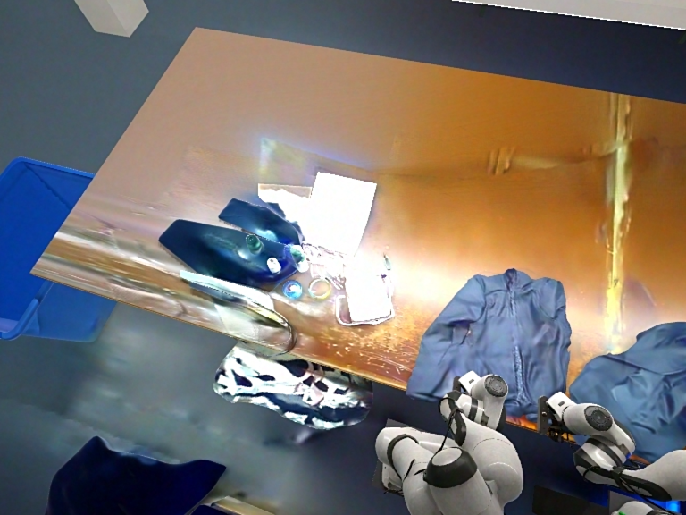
(1) I wonder if the folded dark blue fabric seen at 260,224 is further away from the camera than the point at 590,369. Yes or no?
Solution: Yes.
(2) camera to the large white sheet seen at 330,203 distance pls
Solution: About 193 centimetres.
(3) whats closer to the camera the point at 543,405 or the point at 246,390
Solution: The point at 543,405.
(4) Which one is more in the foreground, the point at 331,227 or the point at 505,369?
Solution: The point at 505,369.
(5) Which one is closer to the lens, the point at 250,301 or the point at 97,499, in this image?
Solution: The point at 250,301.
(6) What's the spatial distance between the large white sheet seen at 330,203 and the folded dark blue fabric seen at 260,224?
Solution: About 36 centimetres.
(7) Based on this photo, what's the distance between the point at 250,301 and the point at 505,369?
Solution: About 110 centimetres.
